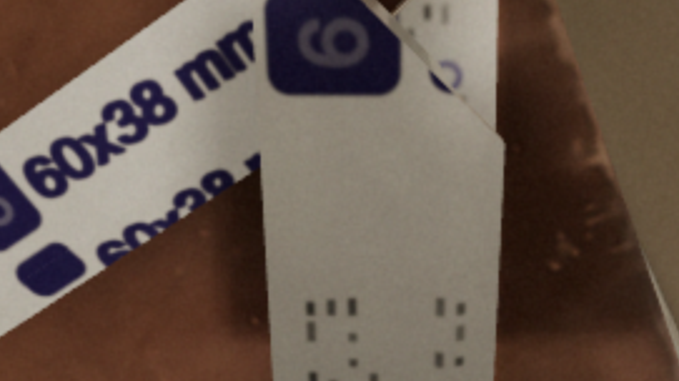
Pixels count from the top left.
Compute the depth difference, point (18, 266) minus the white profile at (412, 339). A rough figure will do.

About 7 cm.

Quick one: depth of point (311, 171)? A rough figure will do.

About 15 cm.

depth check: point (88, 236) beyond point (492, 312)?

Yes.

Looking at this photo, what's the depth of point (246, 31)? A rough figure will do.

About 20 cm.

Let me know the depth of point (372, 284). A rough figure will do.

About 16 cm.

